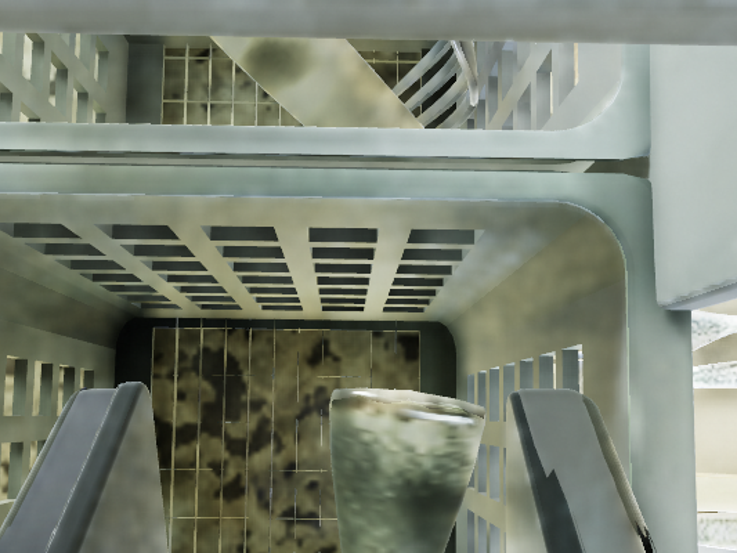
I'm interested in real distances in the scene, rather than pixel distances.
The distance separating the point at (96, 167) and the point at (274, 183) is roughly 1.8 cm.
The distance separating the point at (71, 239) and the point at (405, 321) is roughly 11.8 cm.
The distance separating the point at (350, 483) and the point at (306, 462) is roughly 13.6 cm.
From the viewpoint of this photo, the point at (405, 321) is 24.7 cm away.
